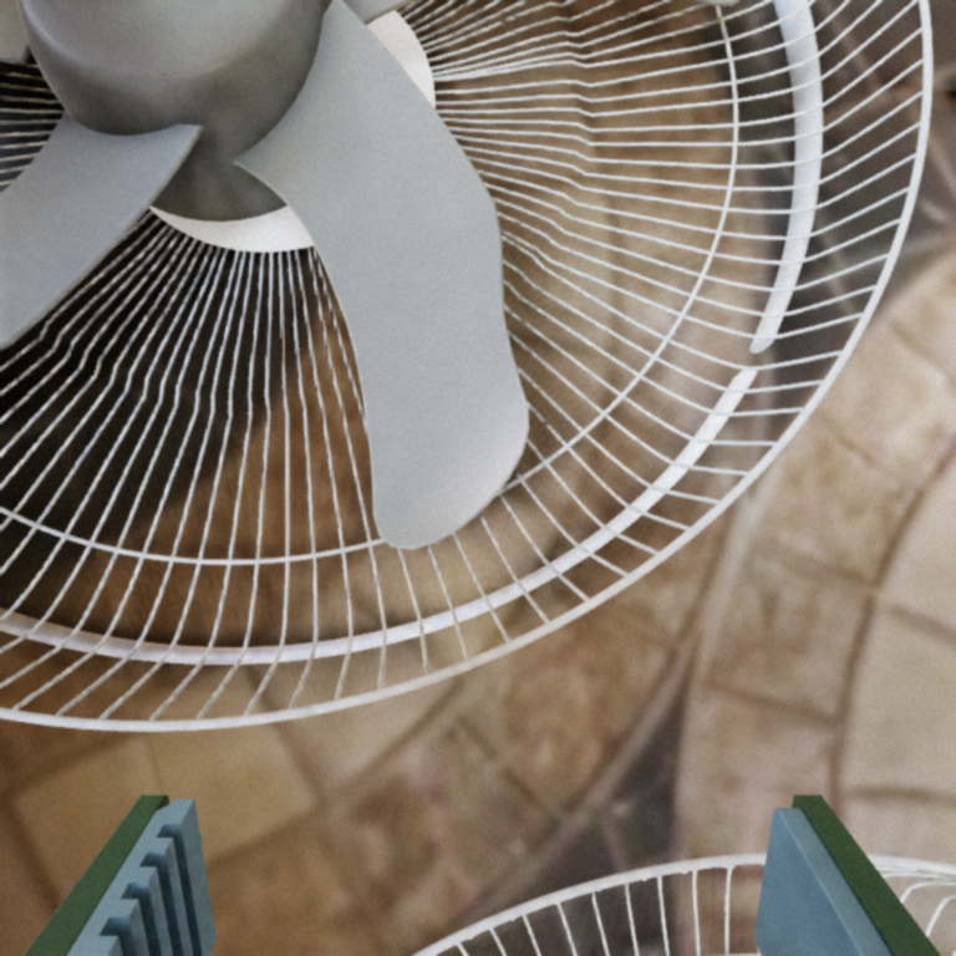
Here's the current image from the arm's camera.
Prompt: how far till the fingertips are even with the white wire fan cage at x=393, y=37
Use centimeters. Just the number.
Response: 21.8

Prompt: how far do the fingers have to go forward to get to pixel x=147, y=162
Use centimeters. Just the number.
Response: 14.1

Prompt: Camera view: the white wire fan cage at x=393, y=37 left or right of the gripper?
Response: left

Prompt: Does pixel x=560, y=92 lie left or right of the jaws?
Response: right

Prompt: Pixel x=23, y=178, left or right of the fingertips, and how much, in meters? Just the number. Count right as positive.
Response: -0.144

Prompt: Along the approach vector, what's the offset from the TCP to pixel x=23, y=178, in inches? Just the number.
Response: 6.0

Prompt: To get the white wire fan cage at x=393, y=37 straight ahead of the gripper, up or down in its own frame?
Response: up

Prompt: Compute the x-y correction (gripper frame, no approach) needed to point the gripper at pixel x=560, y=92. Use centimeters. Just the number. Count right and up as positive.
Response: 3.2, 15.0

